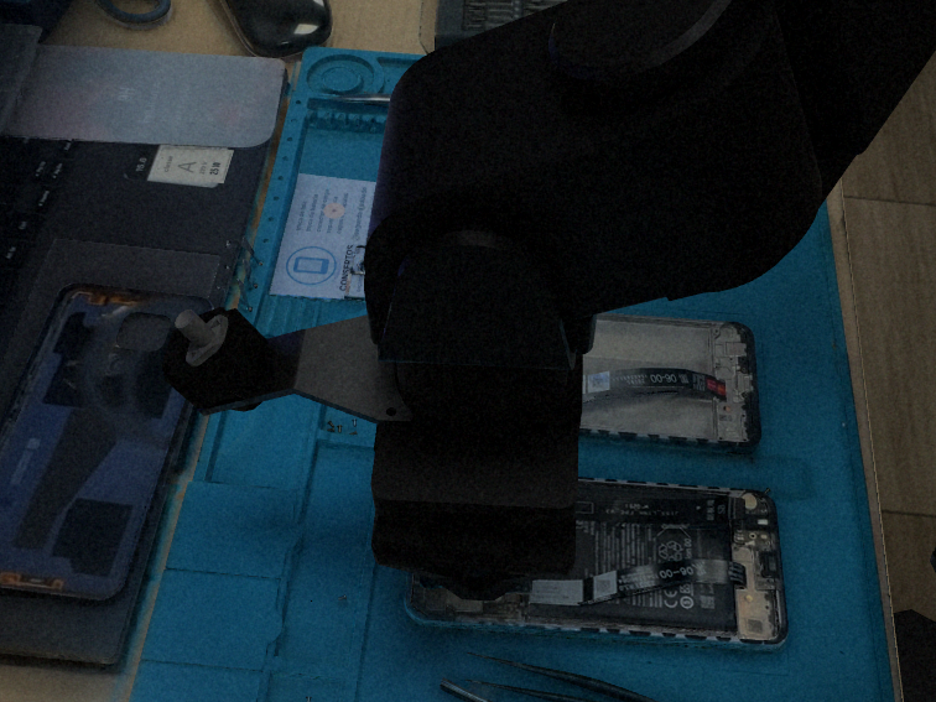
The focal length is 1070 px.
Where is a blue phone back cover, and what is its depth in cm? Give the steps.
Pixel: (98, 492)
Opposite edges: (3, 414), (162, 466)
Span in the image = √((162 − 3)² + (466 − 414)²) = 167 px
Physical span ≈ 7.8 cm
Distance from the camera = focal length × physical span ÷ span in the image = 1070 × 7.8 ÷ 167 = 50.0 cm
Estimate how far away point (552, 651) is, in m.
0.442
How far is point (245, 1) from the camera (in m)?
0.633
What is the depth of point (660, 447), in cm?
49.8
